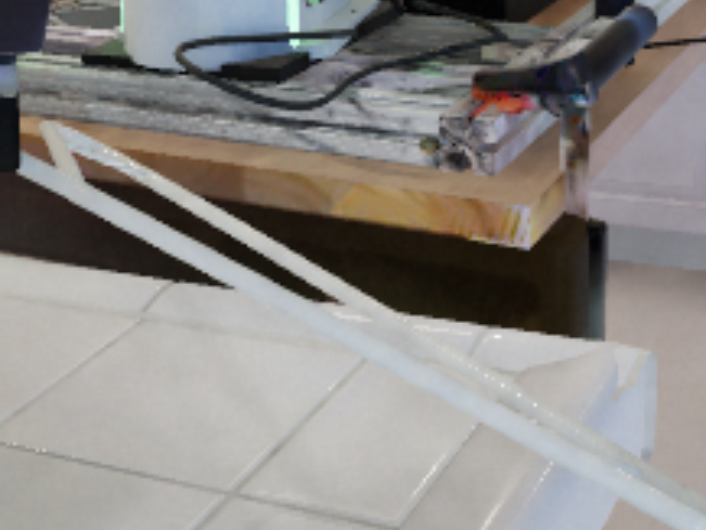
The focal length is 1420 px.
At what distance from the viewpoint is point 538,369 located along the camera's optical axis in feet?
1.843

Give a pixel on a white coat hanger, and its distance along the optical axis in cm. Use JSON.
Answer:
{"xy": [606, 469], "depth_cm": 40.2}

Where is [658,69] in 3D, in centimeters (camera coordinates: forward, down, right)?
(110.5, -15.2, 23.9)

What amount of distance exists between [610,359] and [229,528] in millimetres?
175

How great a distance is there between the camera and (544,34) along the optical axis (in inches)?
42.66

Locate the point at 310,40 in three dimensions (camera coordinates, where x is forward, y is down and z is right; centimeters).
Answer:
(102.6, -16.3, -3.0)

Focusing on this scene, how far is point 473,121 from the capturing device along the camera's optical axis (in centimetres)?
89.4

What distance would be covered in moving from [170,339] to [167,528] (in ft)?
0.479

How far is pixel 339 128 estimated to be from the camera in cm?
95.9

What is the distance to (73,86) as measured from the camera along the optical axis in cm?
103.4

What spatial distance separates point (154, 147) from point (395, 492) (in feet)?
1.794

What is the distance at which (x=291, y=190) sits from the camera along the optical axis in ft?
3.065

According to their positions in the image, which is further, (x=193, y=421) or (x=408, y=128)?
(x=408, y=128)

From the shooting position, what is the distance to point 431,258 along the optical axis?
93.0 centimetres

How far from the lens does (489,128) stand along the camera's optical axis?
0.890 m

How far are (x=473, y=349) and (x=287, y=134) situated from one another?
16.33 inches
